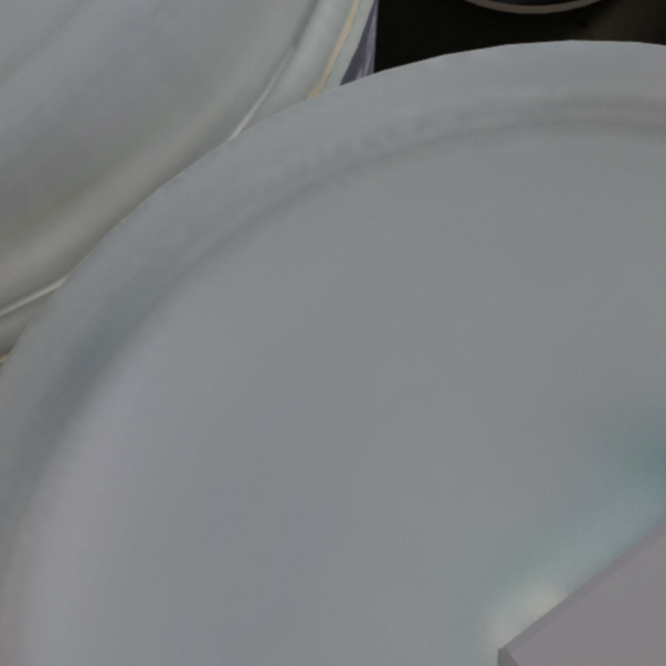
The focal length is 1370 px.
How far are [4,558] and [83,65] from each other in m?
0.030

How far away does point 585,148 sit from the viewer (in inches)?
3.26

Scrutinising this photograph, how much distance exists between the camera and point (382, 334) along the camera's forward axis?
8.2 cm

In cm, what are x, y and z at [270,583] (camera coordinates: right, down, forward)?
(-0.4, 1.5, 7.9)

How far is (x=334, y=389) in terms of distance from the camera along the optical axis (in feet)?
0.267

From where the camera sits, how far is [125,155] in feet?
0.303

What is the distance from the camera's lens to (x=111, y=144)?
0.090 meters

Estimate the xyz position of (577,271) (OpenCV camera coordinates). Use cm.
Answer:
(1.4, -0.4, 8.1)

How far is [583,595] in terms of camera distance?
0.246 feet

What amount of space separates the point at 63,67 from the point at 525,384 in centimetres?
3.4

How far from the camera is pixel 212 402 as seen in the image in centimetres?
8.2

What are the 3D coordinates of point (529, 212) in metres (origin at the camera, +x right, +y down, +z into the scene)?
(0.012, -0.007, 0.082)

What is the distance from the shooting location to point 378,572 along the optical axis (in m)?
0.078

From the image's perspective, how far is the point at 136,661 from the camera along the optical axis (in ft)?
0.260

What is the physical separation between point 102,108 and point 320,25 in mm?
21
